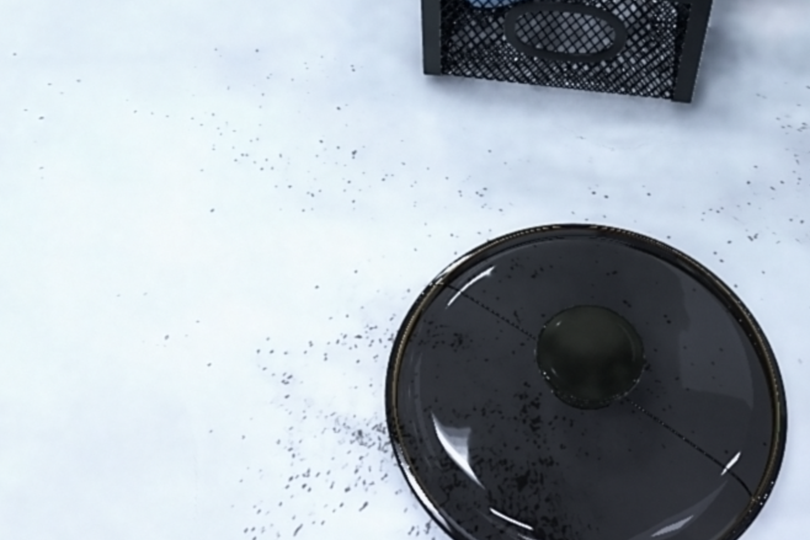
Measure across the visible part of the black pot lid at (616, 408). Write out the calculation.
Actual size ~ 12.1 cm
Edge pixels: (385, 408), (786, 408)
Size in the image = 786 - 385 = 401 px
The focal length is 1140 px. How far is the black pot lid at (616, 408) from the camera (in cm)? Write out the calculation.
Depth = focal length * actual size / size in the image = 1140 * 12.1 / 401 = 34.4 cm
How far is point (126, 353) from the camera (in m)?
0.380
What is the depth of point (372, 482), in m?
0.351
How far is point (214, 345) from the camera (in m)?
0.380
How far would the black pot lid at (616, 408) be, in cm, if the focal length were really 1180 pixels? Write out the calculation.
Depth = focal length * actual size / size in the image = 1180 * 12.1 / 401 = 35.6 cm
